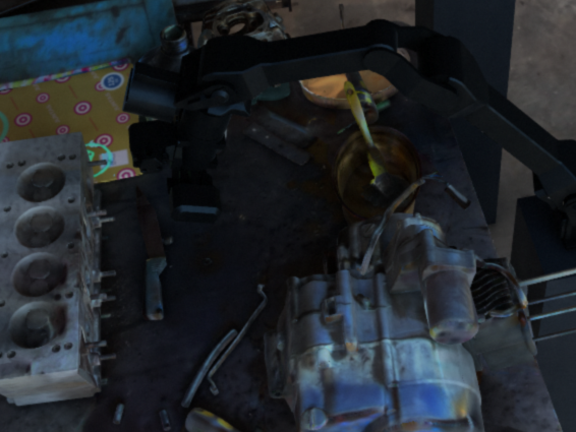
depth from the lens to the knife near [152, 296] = 5.1 ft.
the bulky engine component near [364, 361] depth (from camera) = 4.2 ft.
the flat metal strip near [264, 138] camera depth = 5.6 ft.
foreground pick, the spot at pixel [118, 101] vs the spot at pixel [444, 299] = The spot at pixel [444, 299].
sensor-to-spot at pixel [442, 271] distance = 4.1 ft.
